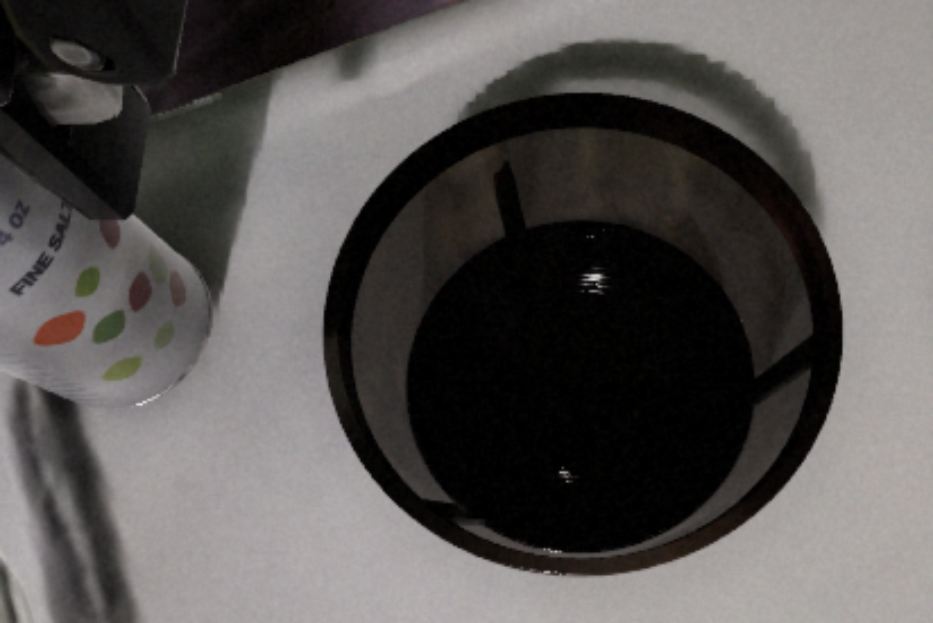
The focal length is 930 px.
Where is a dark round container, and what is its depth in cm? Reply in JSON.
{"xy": [601, 399], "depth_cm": 20.6}
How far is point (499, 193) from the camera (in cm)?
20.1
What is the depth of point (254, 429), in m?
0.208
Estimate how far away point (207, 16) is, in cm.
131.6
